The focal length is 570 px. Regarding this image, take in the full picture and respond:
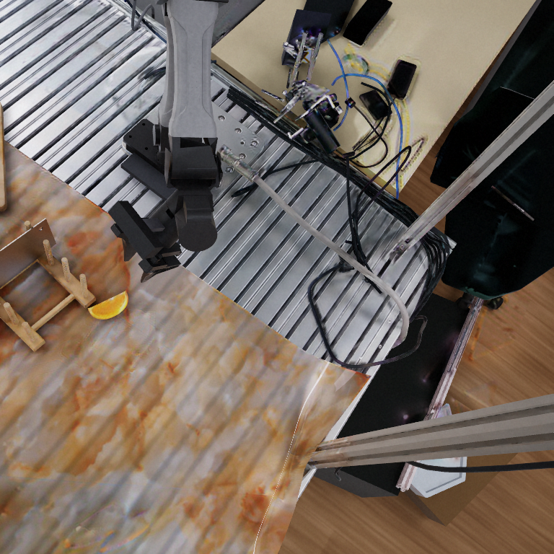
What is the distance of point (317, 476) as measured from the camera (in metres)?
1.733

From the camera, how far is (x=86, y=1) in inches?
50.53

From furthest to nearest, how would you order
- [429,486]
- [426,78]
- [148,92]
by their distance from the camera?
[429,486] → [426,78] → [148,92]

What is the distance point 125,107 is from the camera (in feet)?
3.991

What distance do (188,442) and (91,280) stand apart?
0.342 m

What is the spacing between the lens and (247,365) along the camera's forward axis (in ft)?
3.476

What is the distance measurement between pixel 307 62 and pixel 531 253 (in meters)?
0.901

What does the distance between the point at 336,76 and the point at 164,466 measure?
99.1 cm

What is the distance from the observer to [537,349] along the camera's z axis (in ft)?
6.939

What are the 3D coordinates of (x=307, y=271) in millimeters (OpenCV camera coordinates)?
(62, -11, 1162)

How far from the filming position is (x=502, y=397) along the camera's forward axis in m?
2.007

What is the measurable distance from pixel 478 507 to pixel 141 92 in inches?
62.99

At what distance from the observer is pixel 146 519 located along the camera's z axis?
0.926 metres

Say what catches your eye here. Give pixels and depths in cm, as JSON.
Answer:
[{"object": "wooden rack", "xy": [58, 272], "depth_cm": 102.2}, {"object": "orange wedge", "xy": [104, 308], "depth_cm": 101.2}]

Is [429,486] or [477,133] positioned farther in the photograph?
[429,486]

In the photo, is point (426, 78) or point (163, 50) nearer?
point (163, 50)

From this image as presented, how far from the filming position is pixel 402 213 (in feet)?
4.150

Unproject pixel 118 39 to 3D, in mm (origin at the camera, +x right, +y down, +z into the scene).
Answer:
(-350, -525, 1262)
